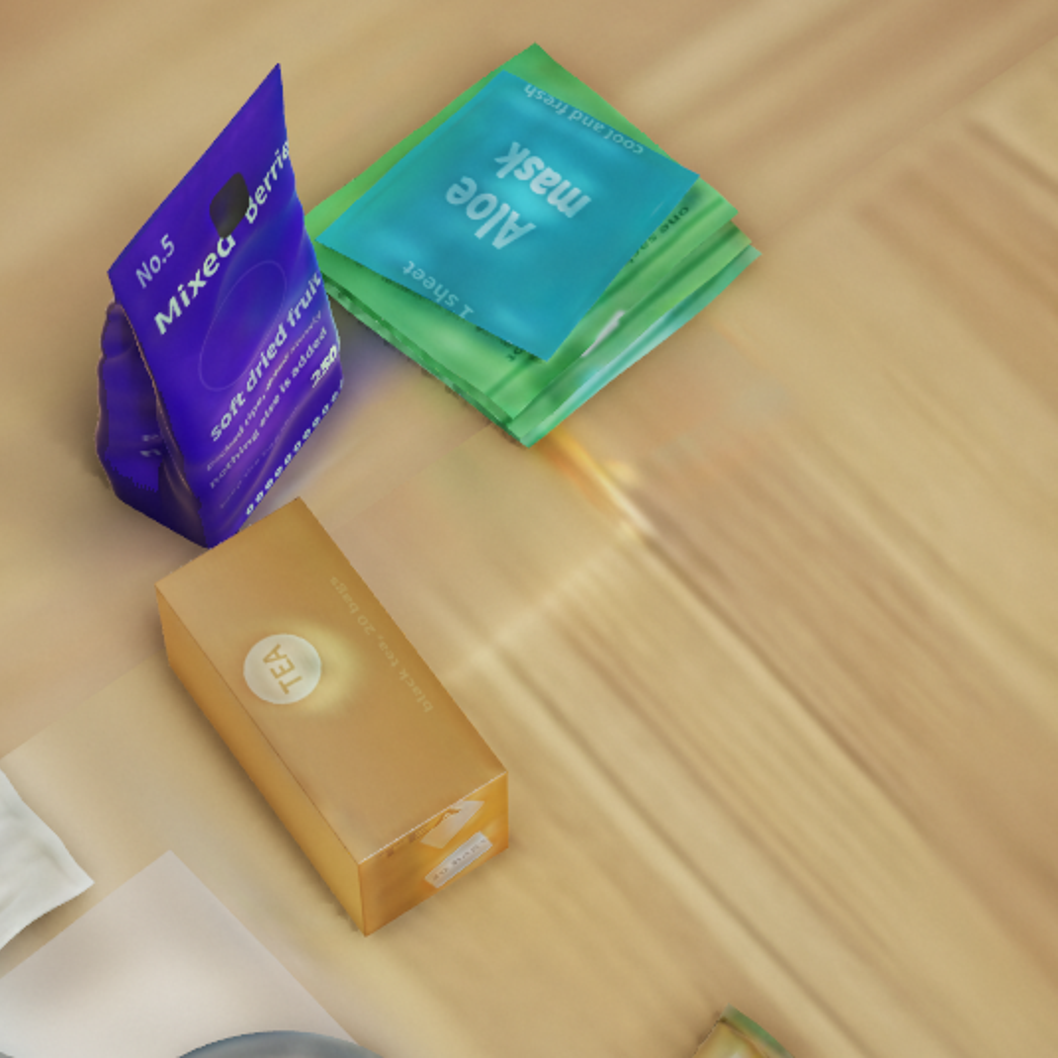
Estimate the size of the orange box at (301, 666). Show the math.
Real size ≈ 16.3 cm
Opposite edges: (215, 547), (454, 879)
Size in pixels = sqrt((454 - 215)^2 + (879 - 547)^2) = 409 px
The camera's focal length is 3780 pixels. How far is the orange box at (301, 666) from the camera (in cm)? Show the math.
Depth = focal length * real size / size in pixels = 3780 * 16.3 / 409 = 150.6 cm
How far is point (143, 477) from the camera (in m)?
1.593
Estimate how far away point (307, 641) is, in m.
1.493
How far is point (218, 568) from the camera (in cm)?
151.0
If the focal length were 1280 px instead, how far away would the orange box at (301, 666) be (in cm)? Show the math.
Depth = focal length * real size / size in pixels = 1280 * 16.3 / 409 = 51.0 cm
